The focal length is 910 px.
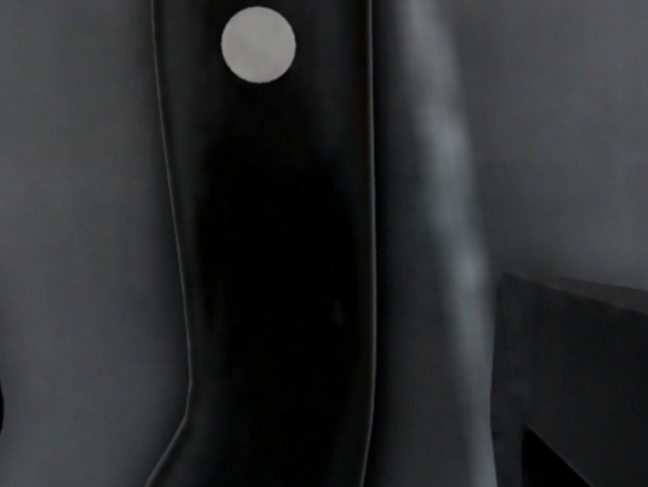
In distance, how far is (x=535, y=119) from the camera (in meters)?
0.096

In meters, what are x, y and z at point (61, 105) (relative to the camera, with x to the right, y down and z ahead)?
(-0.028, -0.014, 0.098)

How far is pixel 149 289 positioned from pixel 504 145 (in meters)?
0.041

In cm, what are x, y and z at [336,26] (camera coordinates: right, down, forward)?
(0.1, -1.9, 7.9)

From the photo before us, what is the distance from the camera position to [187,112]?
0.082 metres

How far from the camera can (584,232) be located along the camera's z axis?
0.098m

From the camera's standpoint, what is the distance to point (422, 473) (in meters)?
0.104

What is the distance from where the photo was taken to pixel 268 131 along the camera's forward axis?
0.266 ft

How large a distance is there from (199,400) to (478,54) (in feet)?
0.148

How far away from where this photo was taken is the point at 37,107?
98mm

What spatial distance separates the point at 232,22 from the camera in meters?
0.079

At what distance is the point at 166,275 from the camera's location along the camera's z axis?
101mm

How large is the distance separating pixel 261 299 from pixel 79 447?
0.035 metres

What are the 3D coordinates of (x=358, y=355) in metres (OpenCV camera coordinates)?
(0.003, 0.011, 0.086)

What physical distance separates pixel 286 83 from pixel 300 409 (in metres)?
0.030

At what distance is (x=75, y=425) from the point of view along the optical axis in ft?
0.342
